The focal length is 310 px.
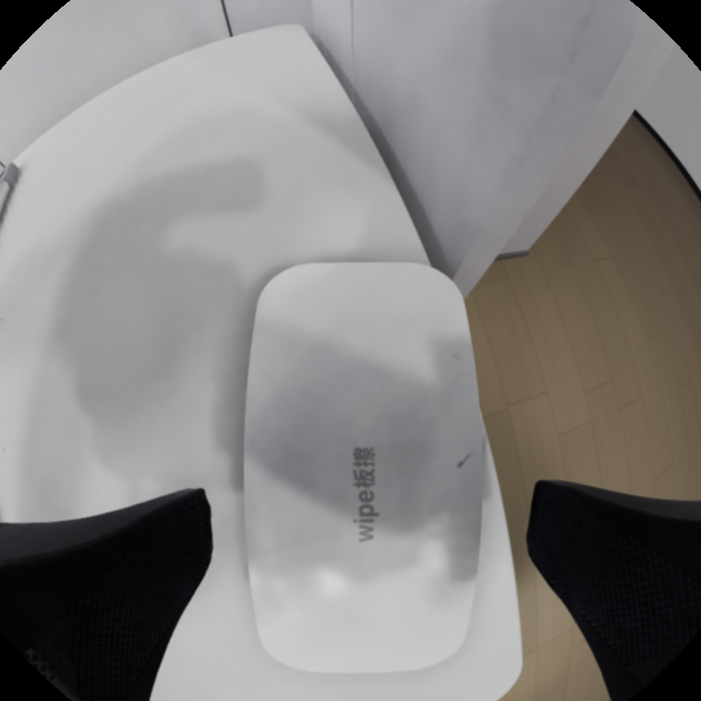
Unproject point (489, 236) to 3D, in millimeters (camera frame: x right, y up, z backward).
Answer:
(54, 44, -106)

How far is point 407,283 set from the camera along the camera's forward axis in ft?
0.283

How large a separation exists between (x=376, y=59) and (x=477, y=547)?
0.231 metres

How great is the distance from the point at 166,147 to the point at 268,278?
0.452 ft

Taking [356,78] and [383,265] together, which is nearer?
[383,265]

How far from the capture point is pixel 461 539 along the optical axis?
0.207 ft

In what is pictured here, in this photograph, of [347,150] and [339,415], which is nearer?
[339,415]

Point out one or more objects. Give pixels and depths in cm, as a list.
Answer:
- white eraser (396,494): 6.5 cm

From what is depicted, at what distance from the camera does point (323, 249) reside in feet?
0.385

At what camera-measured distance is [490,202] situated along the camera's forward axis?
8.8cm

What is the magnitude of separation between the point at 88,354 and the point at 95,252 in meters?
0.060

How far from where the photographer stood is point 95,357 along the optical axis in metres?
0.107

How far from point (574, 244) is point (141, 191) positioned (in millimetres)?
1428

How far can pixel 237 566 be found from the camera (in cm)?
8.6

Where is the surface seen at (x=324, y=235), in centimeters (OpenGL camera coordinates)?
(-1.1, 4.7, -11.9)

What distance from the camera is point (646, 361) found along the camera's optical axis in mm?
874

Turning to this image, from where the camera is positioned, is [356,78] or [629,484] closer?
[356,78]

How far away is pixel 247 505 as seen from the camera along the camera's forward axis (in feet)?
0.220
